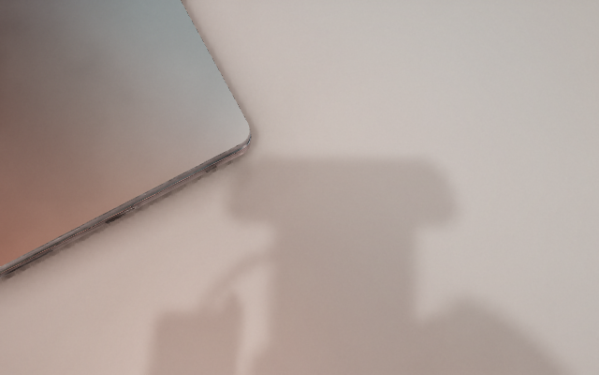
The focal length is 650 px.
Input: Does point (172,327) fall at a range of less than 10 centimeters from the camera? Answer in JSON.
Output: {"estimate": false}
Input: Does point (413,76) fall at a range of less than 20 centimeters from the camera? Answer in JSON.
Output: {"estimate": false}
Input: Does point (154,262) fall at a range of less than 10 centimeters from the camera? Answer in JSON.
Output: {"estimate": false}
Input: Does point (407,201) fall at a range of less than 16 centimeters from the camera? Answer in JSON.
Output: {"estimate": false}
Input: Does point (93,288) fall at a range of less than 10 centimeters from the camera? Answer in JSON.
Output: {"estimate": false}
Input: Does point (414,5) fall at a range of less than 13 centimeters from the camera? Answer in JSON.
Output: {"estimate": false}
